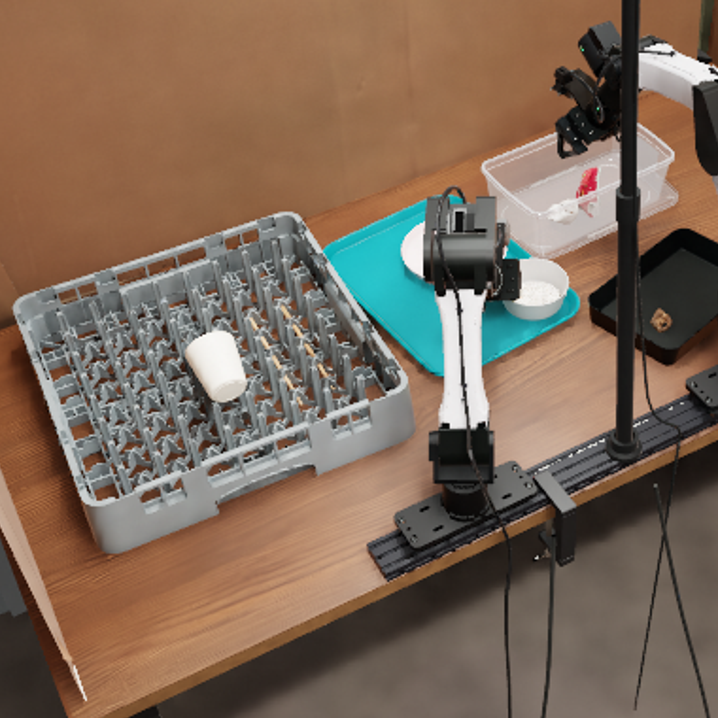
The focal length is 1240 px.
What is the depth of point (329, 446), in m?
1.832
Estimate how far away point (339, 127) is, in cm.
220.6
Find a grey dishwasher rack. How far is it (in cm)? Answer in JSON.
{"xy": [324, 452], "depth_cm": 183.4}
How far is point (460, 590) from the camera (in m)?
2.600
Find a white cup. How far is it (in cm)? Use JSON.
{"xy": [212, 359], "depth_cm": 182.1}
